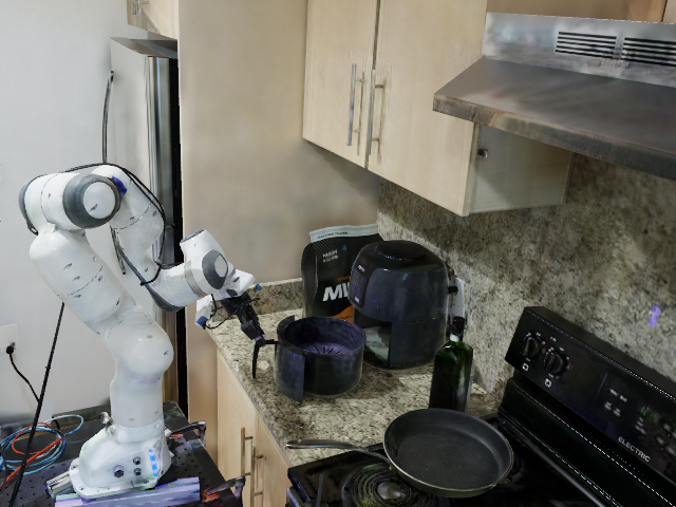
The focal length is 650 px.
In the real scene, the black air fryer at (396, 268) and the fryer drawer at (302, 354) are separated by thirty-five centimetres, point to point.
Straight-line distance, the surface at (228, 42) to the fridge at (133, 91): thirty-eight centimetres.
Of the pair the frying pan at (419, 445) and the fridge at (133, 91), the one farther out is the fridge.
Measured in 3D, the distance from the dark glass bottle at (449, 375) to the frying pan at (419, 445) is eighteen centimetres.
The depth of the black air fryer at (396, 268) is one hundred seventy-seven centimetres.
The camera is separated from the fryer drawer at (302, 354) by one hundred sixty-eight centimetres.
